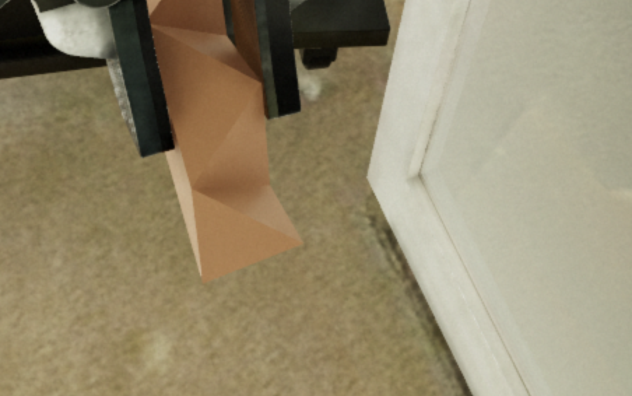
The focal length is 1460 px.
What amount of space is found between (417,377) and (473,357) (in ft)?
0.45

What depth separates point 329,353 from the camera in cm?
115.8

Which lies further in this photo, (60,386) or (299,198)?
(299,198)

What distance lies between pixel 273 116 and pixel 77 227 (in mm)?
914

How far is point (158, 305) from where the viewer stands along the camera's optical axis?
1.17 m

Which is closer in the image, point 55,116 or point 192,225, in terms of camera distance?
point 192,225

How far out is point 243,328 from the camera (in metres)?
1.16

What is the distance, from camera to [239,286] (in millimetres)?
1177

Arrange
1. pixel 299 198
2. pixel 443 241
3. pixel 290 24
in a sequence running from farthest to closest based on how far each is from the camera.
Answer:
pixel 299 198 → pixel 443 241 → pixel 290 24

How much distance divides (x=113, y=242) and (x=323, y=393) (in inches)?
8.31

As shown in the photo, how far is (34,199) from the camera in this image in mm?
1197

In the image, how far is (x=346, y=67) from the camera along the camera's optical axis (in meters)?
1.27

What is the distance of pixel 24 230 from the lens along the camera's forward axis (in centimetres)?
118.5

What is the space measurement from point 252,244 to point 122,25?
0.05 meters

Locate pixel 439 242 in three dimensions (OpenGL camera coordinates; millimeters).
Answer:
(86, -31, -1010)

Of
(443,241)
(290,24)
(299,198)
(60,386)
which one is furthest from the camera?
(299,198)

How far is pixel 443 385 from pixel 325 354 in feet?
0.32

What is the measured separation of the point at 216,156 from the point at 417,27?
612 mm

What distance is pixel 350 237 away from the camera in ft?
3.94

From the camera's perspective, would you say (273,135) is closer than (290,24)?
No

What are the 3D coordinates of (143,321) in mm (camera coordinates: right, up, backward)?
(-137, -98, -1159)

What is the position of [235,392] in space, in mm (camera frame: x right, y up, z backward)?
(-63, -152, -1140)

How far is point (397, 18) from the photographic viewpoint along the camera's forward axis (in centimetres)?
129.1
